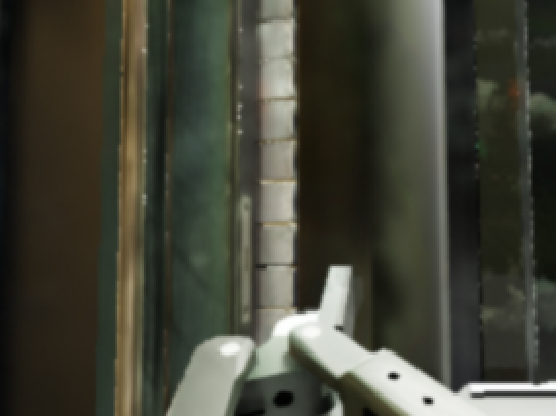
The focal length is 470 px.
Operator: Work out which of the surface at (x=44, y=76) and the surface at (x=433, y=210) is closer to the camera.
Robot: surface at (x=433, y=210)
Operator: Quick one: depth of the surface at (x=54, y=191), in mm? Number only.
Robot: 862
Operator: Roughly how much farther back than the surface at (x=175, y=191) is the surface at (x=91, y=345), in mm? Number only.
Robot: 534
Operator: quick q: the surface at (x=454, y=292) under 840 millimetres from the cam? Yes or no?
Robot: yes
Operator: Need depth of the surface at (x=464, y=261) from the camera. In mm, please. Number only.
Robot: 495
